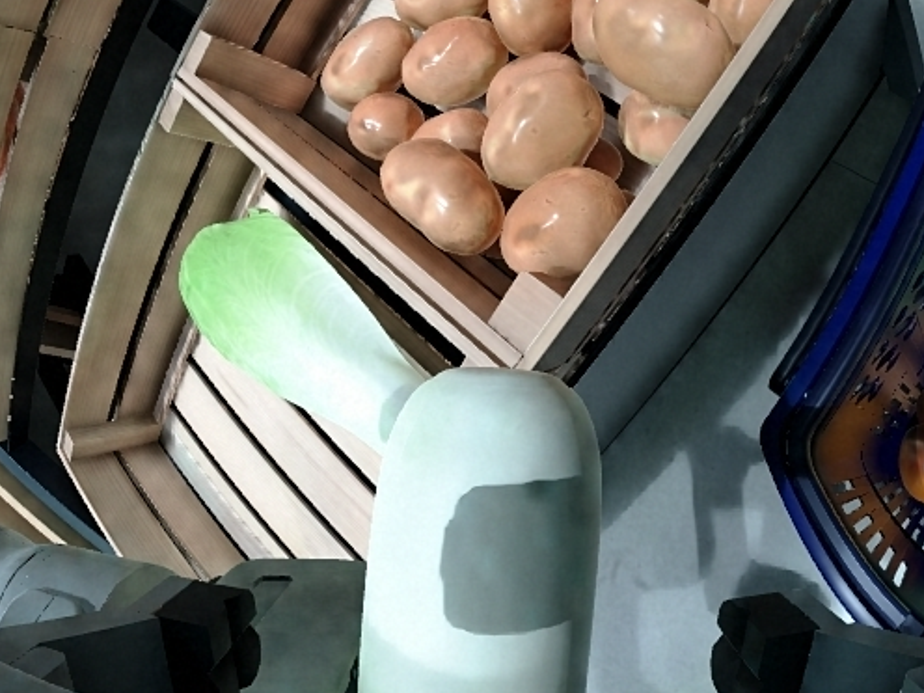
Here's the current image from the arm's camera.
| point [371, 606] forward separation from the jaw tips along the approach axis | 0.057 metres |
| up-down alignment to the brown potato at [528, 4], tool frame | Up 0.261 metres |
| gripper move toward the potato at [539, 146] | Right 0.027 metres, then up 0.151 metres, then forward 0.209 metres |
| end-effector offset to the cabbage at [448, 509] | Left 0.009 metres, then up 0.009 metres, then forward 0.047 metres |
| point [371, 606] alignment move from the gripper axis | Left 0.031 metres, then down 0.023 metres |
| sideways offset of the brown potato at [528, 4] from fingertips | Right 0.025 metres |
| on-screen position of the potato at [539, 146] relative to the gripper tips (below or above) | Above |
